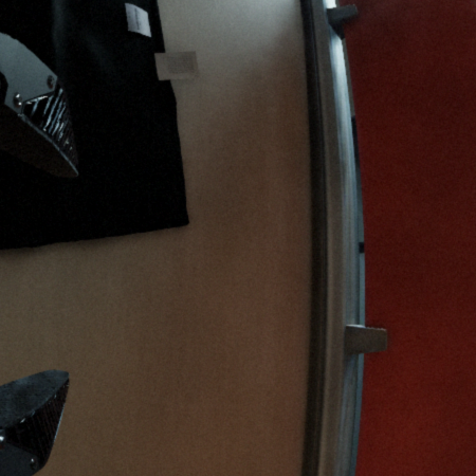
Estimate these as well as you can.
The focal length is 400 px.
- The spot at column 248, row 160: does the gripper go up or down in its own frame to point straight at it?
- Up
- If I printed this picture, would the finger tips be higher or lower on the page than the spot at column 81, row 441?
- Higher
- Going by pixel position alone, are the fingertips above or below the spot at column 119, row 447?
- Above
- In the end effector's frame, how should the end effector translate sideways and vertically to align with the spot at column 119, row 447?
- 3.0 centimetres left; 16.2 centimetres down
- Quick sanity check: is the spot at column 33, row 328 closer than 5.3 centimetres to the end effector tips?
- No
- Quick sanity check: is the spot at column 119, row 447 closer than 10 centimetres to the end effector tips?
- No
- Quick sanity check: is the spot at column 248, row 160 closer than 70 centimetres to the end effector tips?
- Yes
